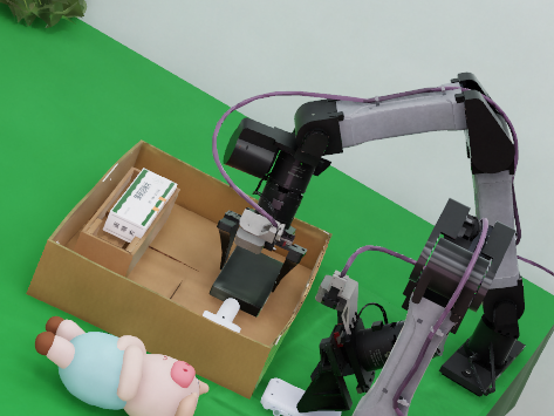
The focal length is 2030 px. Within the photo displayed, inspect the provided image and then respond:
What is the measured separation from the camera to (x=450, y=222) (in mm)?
2445

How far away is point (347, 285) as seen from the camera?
272.3 cm

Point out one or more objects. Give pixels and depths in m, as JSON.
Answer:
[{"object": "pink plush pig", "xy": [107, 366], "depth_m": 2.557}]

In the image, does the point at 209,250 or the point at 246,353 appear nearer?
the point at 246,353

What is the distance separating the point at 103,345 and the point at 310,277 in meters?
0.525

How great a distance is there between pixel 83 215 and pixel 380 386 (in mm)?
652

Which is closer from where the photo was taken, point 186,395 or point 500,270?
point 186,395

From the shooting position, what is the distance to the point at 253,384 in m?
2.759

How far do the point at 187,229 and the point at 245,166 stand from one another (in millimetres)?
228

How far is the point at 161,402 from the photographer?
8.412 ft

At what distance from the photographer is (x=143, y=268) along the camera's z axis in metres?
2.944

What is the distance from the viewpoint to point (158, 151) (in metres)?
3.135

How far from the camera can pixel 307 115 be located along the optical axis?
9.488 ft

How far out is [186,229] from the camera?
3.096 m

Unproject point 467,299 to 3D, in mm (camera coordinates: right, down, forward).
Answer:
(226, 108, 2407)

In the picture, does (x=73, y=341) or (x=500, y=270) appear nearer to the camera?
(x=73, y=341)

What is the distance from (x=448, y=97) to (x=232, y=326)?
0.447 meters

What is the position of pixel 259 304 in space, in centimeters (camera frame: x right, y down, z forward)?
(-2.5, 13.9, 294.3)
